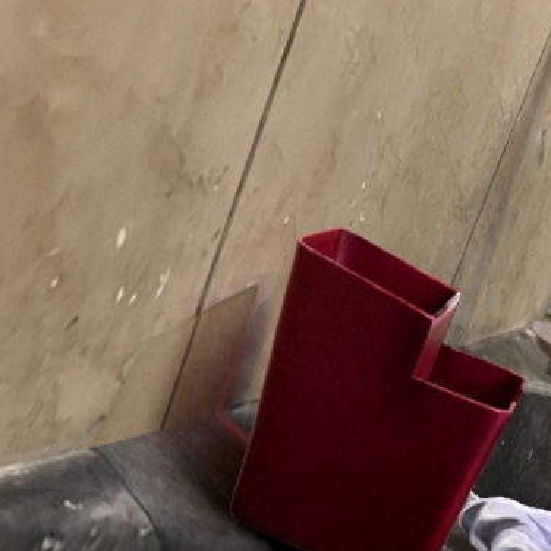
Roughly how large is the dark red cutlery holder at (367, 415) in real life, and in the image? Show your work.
Physical size: about 14.1 cm
Edge pixels: (303, 550), (429, 274)
Apparent size = sqrt((429 - 303)^2 + (550 - 274)^2) = 303 px
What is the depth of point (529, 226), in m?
0.92
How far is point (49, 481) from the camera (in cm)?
43.4
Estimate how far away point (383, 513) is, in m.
0.47
